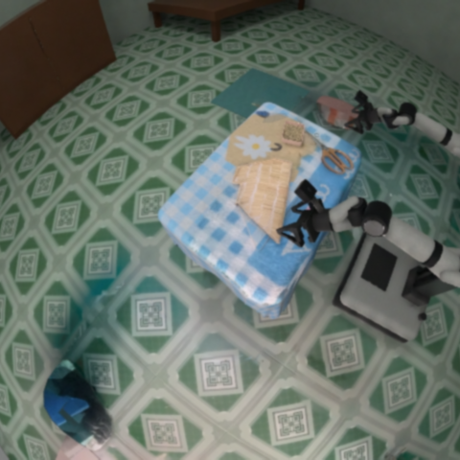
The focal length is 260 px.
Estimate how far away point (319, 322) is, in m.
1.212
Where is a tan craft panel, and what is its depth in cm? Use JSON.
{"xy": [264, 198], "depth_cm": 81.8}
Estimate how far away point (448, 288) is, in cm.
83.5
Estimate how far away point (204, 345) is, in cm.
114.8
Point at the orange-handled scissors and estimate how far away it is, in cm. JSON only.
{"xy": [332, 154], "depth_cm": 90.9}
